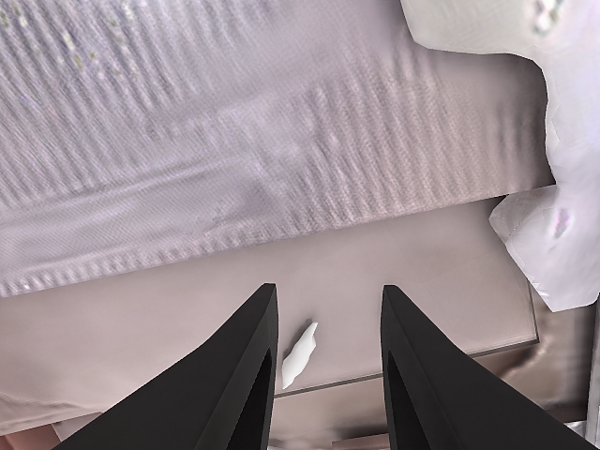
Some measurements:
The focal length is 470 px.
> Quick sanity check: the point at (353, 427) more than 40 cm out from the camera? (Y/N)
N
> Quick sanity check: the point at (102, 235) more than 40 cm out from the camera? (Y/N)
N
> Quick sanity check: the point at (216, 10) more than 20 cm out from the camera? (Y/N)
N
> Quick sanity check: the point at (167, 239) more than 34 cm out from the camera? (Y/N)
N
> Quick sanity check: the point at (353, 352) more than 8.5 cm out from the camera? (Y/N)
Y
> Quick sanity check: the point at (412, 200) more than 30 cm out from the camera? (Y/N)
N
